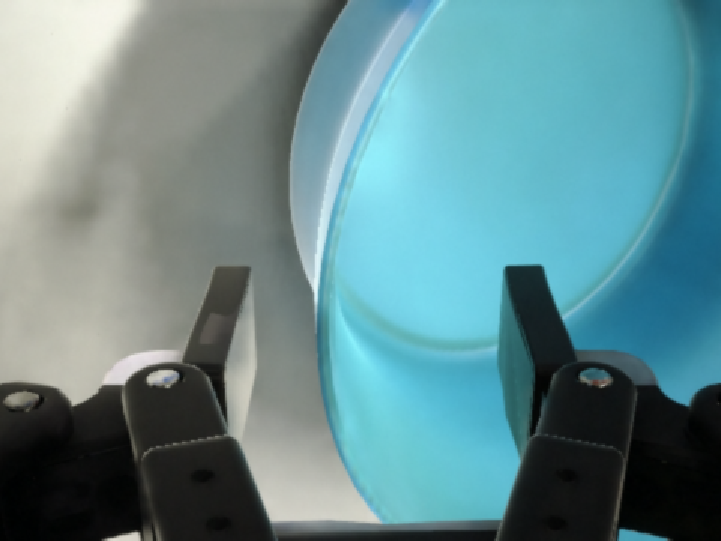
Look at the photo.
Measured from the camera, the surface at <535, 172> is 0.29m away.
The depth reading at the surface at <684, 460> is 0.14m.
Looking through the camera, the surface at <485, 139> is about 0.28m away.
